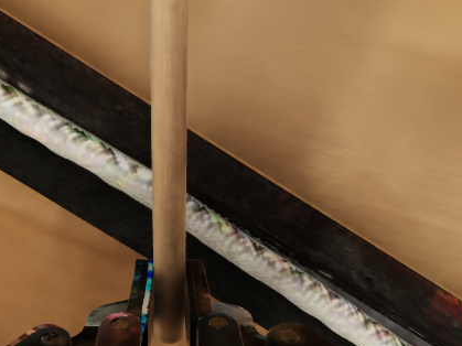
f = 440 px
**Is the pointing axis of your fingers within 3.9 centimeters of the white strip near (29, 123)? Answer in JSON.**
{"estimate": false}

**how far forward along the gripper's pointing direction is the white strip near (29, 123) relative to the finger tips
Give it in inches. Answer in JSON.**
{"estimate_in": 1.8}

